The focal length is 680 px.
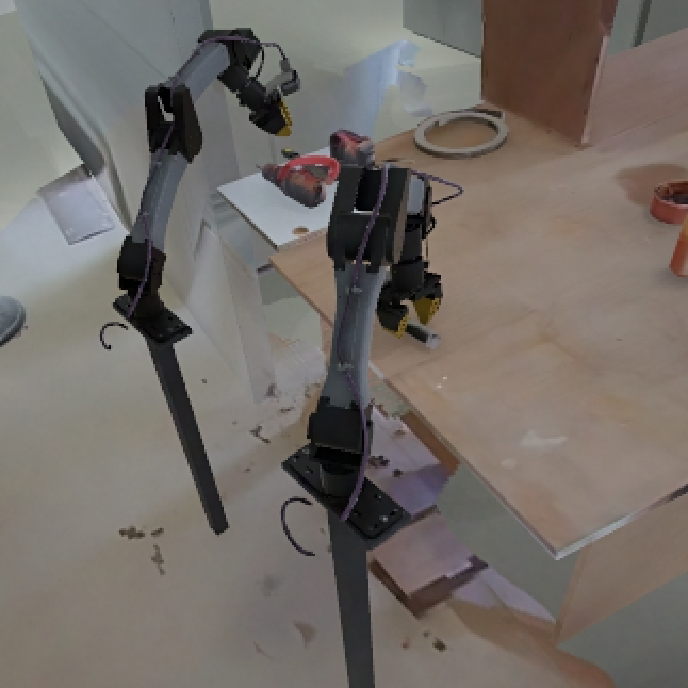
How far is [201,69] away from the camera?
138.7 cm

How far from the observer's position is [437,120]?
1.945 meters

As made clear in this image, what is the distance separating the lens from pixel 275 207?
166.7 cm

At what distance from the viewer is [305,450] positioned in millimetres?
1072

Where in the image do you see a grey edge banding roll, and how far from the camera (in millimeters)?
(480,118), 1937 millimeters

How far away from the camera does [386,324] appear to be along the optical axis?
124.5 centimetres

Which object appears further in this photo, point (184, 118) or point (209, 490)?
point (209, 490)

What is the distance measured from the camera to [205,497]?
69.24 inches

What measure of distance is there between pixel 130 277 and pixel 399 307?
53.9cm

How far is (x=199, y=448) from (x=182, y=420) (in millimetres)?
118

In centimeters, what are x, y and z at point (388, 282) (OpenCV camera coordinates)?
(7.6, -10.7, 124.6)

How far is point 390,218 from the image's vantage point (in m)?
0.908

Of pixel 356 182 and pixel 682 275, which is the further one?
pixel 682 275

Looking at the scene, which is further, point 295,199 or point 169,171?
point 295,199

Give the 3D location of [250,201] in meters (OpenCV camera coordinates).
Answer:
(-0.235, -0.349, 1.702)

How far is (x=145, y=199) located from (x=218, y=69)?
321 millimetres

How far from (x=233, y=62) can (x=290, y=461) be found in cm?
89.3

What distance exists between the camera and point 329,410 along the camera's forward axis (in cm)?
93.9
